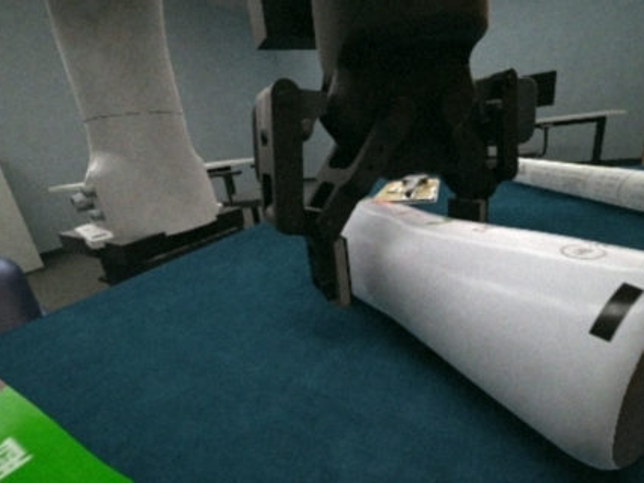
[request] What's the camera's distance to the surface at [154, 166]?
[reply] The depth is 0.369 meters.
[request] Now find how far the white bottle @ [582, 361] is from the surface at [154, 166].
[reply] Around 0.410 meters.
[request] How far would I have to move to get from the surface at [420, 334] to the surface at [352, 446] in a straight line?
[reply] ~0.051 meters
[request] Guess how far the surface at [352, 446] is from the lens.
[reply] Roughly 0.111 meters from the viewpoint.
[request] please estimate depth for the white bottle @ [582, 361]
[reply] Approximately 0.075 meters.
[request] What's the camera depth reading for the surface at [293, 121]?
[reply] The surface at [293, 121] sits about 0.119 meters away.
